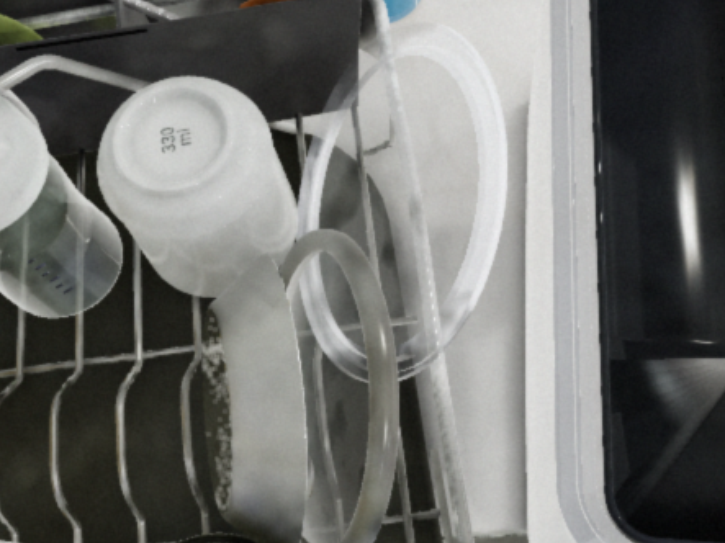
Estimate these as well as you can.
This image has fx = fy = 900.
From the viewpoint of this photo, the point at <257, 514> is 34.3 centimeters away.
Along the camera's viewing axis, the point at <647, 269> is 31.5 centimeters out.
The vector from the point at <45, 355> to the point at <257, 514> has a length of 21.6 centimeters.
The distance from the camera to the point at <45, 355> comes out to 50.0 centimeters.
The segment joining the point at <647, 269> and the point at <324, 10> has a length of 18.4 centimeters.
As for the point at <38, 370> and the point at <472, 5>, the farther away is the point at <472, 5>.
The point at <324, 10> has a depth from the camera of 40.1 centimeters.
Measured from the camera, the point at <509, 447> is 47.0 centimeters away.
